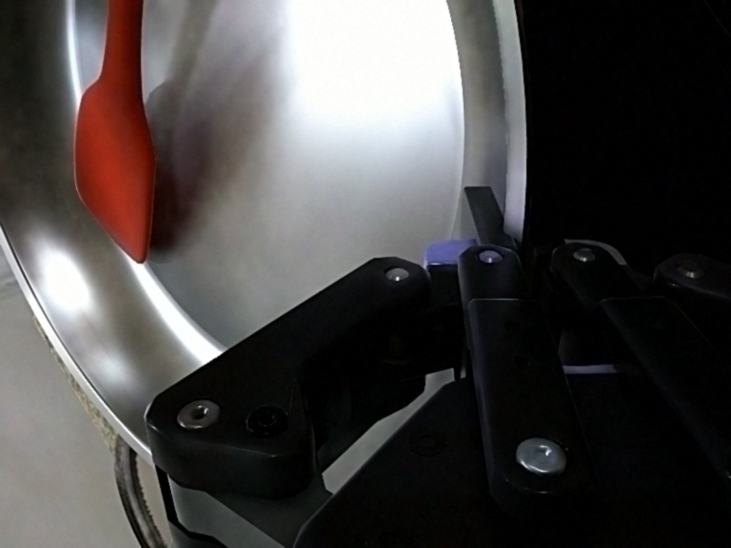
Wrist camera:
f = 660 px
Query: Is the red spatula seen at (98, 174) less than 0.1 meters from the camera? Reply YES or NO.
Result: NO.
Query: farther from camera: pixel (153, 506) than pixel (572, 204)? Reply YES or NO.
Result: YES.
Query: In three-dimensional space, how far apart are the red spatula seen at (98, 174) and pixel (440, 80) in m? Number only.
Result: 0.187
